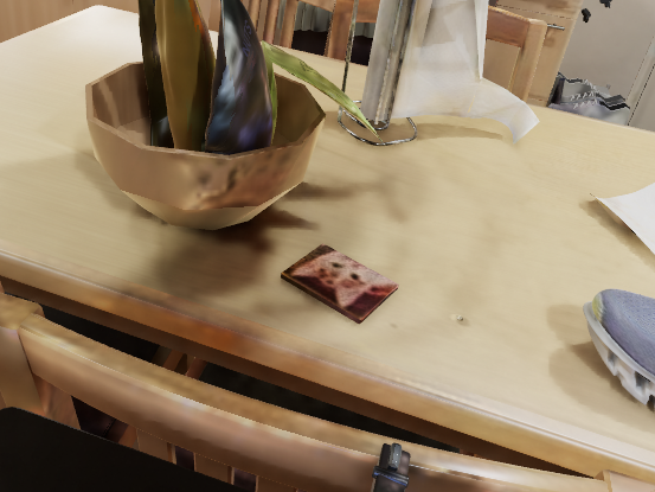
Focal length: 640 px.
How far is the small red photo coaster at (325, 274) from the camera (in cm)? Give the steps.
Actual size: about 9.7 cm
Opposite edges: (301, 258), (380, 305)
Size in the image = sqrt((380 - 301)^2 + (305 - 258)^2) = 92 px
Distance from the camera = focal length * actual size / size in the image = 640 * 9.7 / 92 = 67.5 cm
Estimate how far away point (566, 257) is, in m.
0.735
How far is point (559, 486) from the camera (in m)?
0.358
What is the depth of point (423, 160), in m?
0.897
